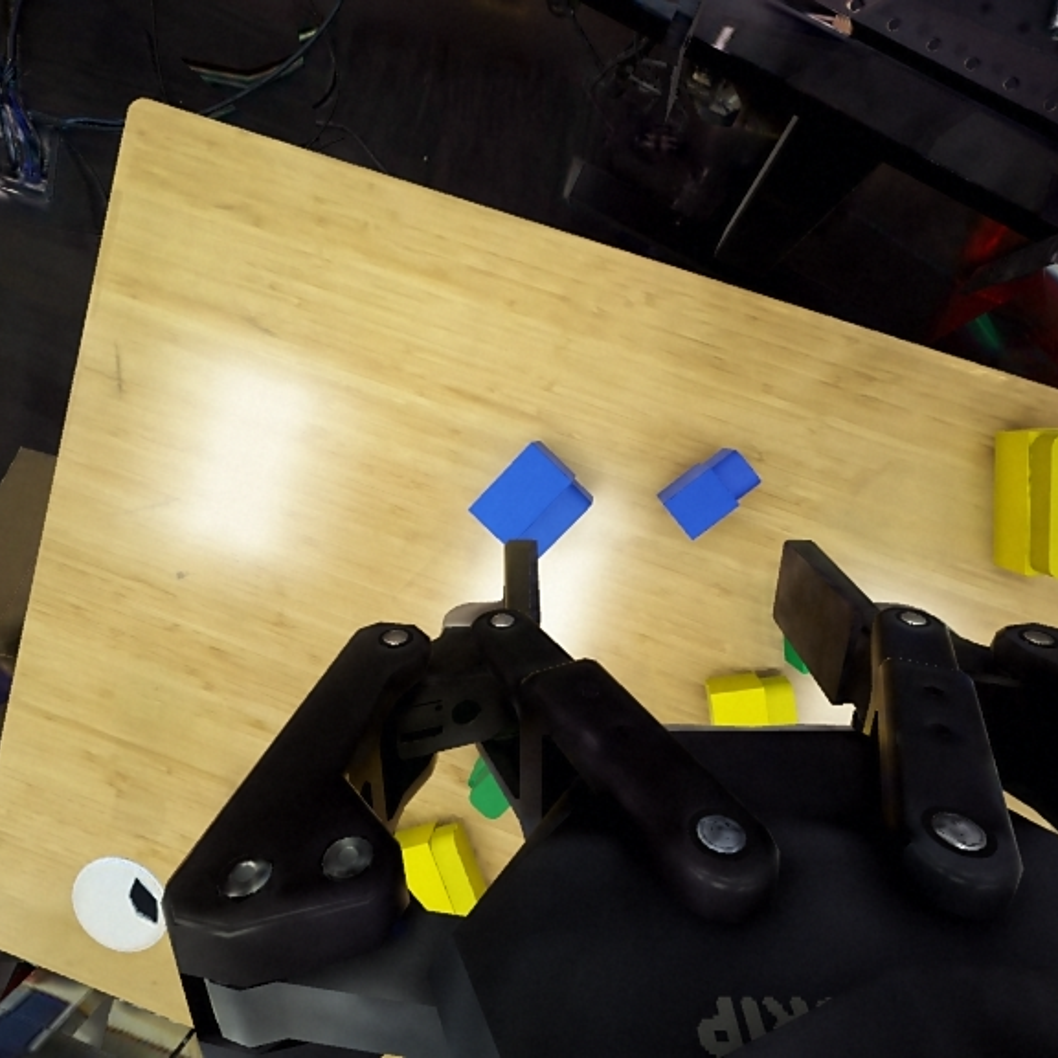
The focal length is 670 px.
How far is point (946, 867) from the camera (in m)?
0.067
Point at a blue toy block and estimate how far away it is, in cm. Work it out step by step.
Pixel: (535, 513)
Endpoints: (497, 537), (567, 467)
Size in pixels = sqrt((567 - 497)**2 + (537 - 467)**2) = 99 px
True size ~ 7.2 cm
Distance from the camera = focal length * true size / size in pixels = 670 * 7.2 / 99 = 48.7 cm
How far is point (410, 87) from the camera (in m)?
1.215
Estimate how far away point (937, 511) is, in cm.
48.0
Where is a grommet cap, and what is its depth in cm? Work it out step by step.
Pixel: (100, 913)
Endpoints: (85, 870), (155, 940)
Size in pixels = sqrt((155 - 85)**2 + (940 - 870)**2) = 99 px
True size ~ 8.9 cm
Distance from the camera = focal length * true size / size in pixels = 670 * 8.9 / 99 = 60.2 cm
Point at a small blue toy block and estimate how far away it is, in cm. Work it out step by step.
Pixel: (706, 507)
Endpoints: (674, 518), (747, 461)
Size in pixels = sqrt((747 - 674)**2 + (518 - 461)**2) = 93 px
True size ~ 5.9 cm
Distance from the camera = focal length * true size / size in pixels = 670 * 5.9 / 93 = 42.5 cm
